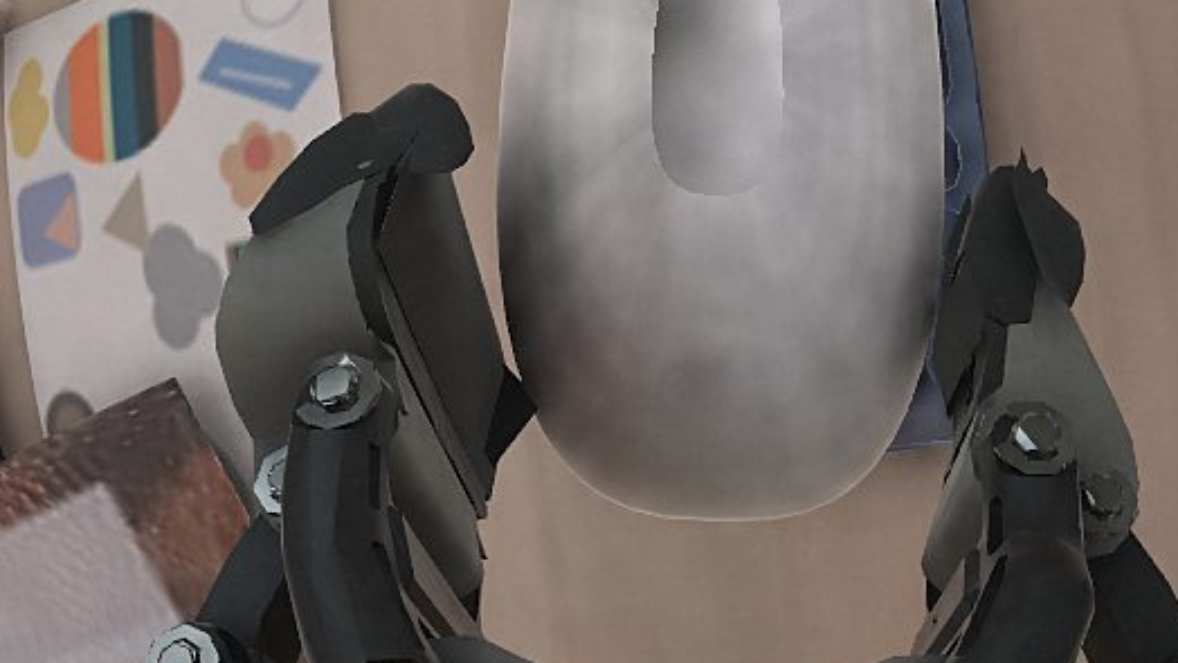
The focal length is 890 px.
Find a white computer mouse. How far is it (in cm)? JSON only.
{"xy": [718, 41], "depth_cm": 11.3}
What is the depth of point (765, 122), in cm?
11.2
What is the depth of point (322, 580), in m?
0.06
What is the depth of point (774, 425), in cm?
12.2
